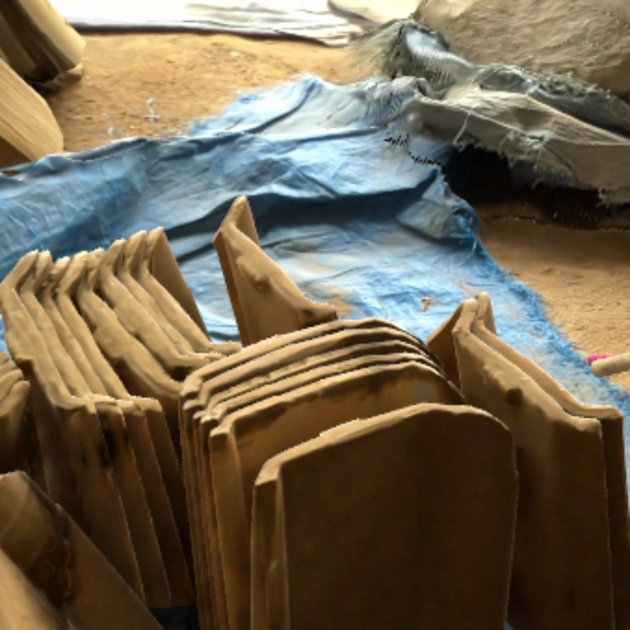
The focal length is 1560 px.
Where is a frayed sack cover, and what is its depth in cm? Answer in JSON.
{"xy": [543, 138], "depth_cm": 190.7}
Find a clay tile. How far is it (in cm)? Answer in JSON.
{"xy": [396, 497], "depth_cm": 120.3}
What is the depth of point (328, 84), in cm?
219.1
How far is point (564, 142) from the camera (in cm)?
191.4
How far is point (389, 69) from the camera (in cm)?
213.6
